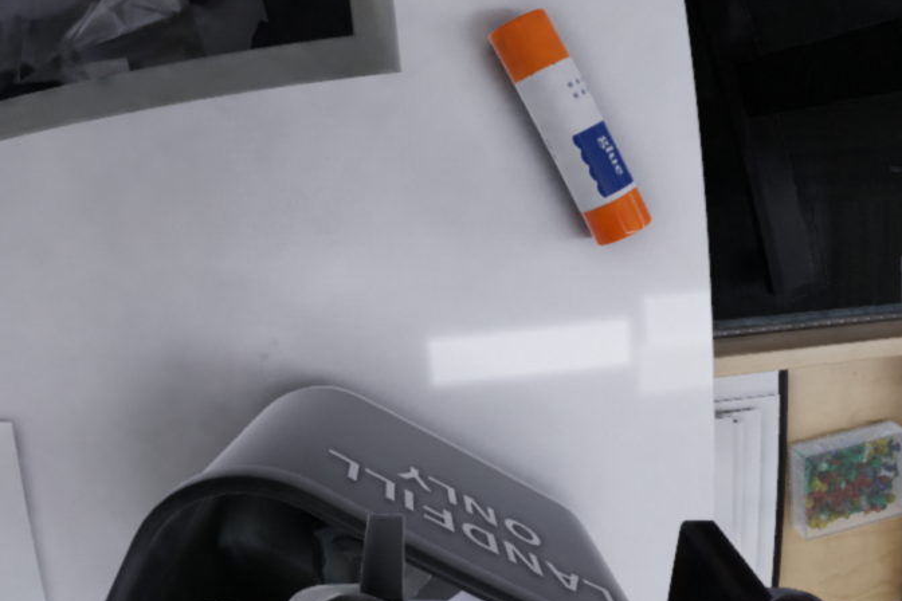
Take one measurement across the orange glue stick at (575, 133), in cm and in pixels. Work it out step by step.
Actual size ~ 7.8 cm
Endpoints: (542, 69), (628, 235)
Size in the image = sqrt((628 - 542)**2 + (235 - 69)**2) = 187 px
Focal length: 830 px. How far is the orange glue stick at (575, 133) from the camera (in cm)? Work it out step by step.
Depth = focal length * actual size / size in the image = 830 * 7.8 / 187 = 34.6 cm
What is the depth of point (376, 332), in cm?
37.2
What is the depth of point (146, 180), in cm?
35.5
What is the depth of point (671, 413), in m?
0.382
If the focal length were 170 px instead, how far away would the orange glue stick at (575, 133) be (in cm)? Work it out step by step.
Depth = focal length * actual size / size in the image = 170 * 7.8 / 187 = 7.1 cm
